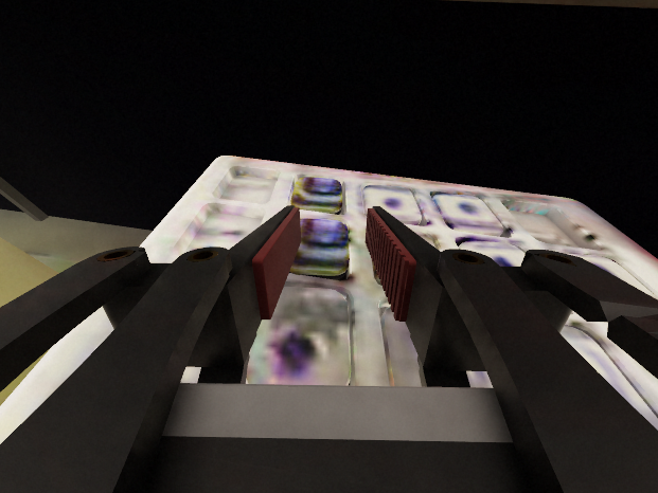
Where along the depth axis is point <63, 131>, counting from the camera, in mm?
It's roughly 672 millimeters from the lens.

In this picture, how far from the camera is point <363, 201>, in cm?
The camera is 17.6 centimeters from point <363, 201>.

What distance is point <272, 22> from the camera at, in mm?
Roughly 416 millimeters from the viewpoint.

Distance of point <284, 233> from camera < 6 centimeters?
no

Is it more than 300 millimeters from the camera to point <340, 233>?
no

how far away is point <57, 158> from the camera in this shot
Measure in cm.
75.4 centimeters.

